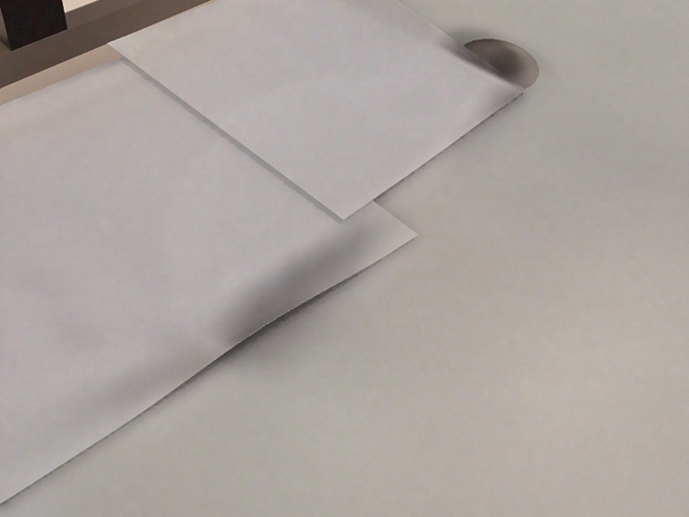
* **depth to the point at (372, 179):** 51 centimetres
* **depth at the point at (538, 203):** 52 centimetres
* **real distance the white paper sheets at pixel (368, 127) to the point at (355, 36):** 10 centimetres
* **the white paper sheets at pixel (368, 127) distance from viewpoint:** 54 centimetres
